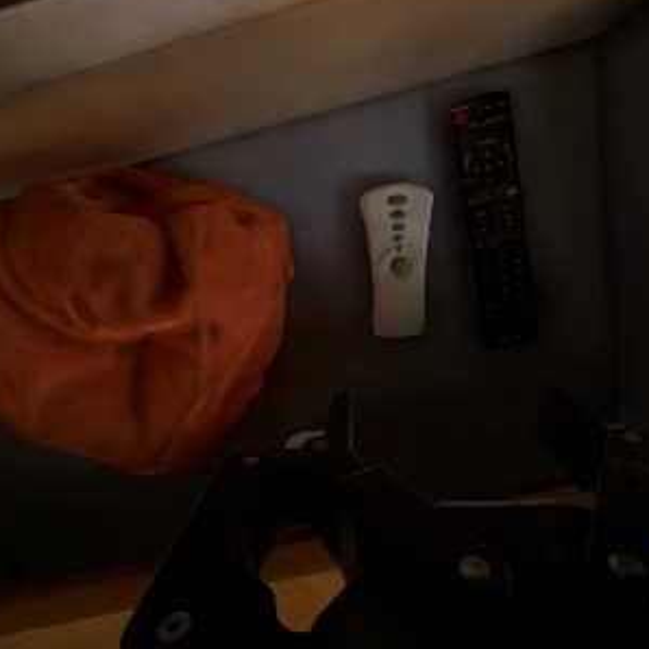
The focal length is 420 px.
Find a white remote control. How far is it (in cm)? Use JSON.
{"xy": [408, 227], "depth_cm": 35.0}
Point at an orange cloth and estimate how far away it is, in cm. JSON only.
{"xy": [96, 308], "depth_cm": 24.7}
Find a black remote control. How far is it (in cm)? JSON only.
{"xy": [486, 142], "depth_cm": 33.6}
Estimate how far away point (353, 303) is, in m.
0.404
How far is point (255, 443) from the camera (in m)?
0.452
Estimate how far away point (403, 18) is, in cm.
22.0
